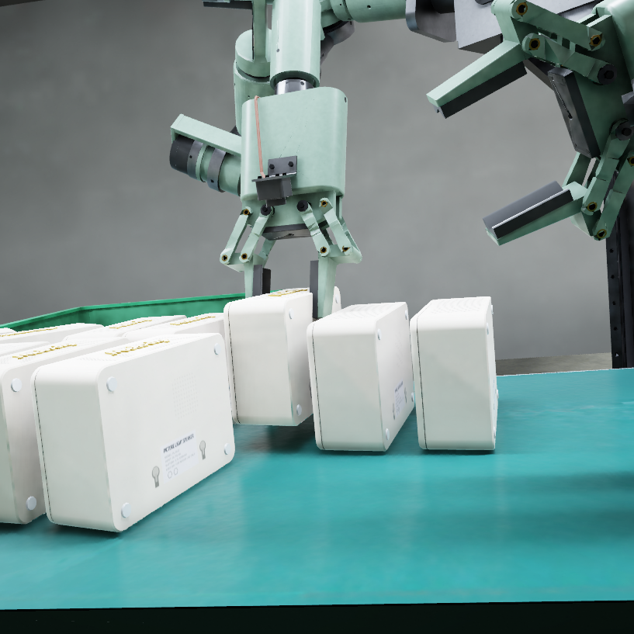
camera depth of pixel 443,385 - 475 mm
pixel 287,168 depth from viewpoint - 569 mm
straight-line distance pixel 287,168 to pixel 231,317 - 147 mm
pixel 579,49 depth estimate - 356 mm
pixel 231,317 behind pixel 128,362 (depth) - 117 mm
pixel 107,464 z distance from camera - 376 mm
